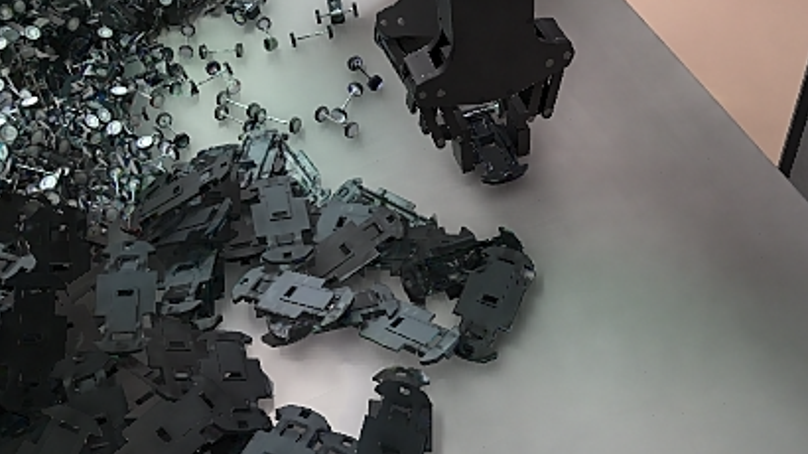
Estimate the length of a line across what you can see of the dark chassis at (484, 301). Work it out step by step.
Physical size ≈ 3.0 cm
Opposite edges: (461, 291), (516, 316)
Size in the image = √((516 − 461)² + (316 − 291)²) = 60 px
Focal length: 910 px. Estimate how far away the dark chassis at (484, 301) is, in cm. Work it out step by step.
Distance = focal length × physical size / size in the image = 910 × 3.0 / 60 = 45.5 cm
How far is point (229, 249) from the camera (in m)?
0.48
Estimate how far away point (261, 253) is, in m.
0.48
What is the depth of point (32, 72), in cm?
59.2
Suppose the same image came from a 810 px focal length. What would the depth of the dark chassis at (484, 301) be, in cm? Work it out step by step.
Distance = focal length × physical size / size in the image = 810 × 3.0 / 60 = 40.5 cm
